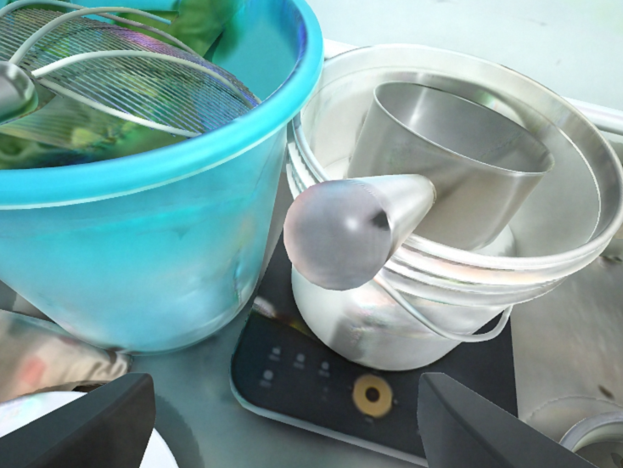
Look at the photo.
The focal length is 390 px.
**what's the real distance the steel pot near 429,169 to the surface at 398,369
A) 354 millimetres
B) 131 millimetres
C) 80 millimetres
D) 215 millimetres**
D)

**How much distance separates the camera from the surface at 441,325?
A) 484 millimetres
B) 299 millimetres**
B)

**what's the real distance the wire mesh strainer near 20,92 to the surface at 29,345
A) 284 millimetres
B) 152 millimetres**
A)

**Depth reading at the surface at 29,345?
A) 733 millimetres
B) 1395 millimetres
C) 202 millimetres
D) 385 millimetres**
D)

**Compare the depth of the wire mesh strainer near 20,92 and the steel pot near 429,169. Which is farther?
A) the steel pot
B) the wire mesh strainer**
A)

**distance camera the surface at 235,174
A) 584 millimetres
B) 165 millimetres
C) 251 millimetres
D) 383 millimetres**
C)

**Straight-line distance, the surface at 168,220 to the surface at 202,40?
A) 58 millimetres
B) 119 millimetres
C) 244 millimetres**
C)

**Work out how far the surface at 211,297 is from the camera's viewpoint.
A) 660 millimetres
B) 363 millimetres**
B)

